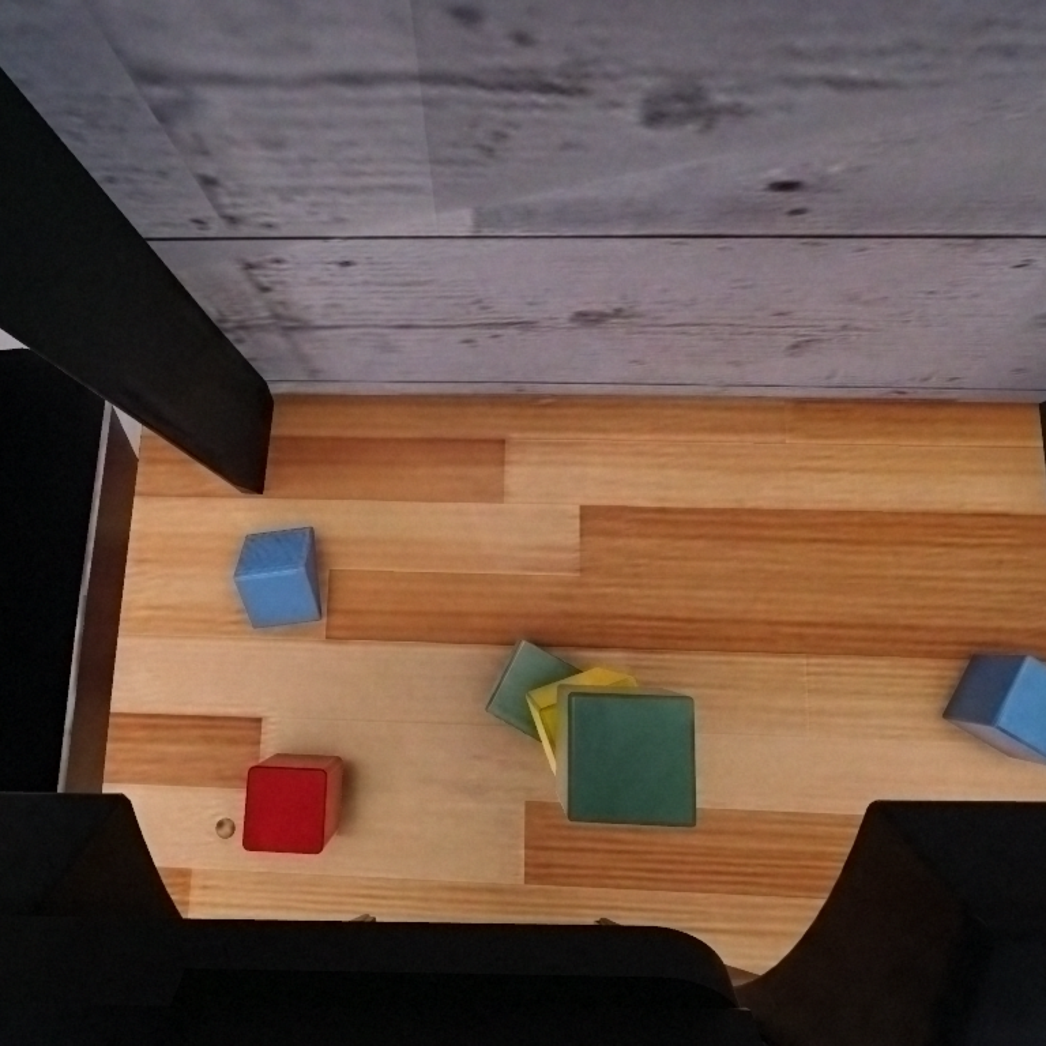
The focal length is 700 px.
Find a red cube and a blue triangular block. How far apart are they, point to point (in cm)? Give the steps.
Red cube: pixel (288, 785), depth ≈ 25.1 cm
Blue triangular block: pixel (288, 591), depth ≈ 27.8 cm
Offset across the image ≈ 6.7 cm
Depth offset = 27.8 - 25.1 = 2.7 cm
Total distance = √(offset across the image² + depth offset²) = √(6.7² + 2.7²) = 7.2 cm
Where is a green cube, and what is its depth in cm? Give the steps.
Pixel: (617, 727)
Edge pixels: (555, 753), (695, 758)
Size in the image = √((695 - 555)² + (758 - 753)²) = 140 px
Actual size ≈ 3.4 cm
Depth = focal length × actual size / size in the image = 700 × 3.4 / 140 = 17.0 cm
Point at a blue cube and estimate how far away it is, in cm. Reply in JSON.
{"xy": [1019, 723], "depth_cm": 24.2}
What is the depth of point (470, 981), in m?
0.036
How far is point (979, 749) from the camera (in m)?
0.269
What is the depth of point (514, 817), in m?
0.274
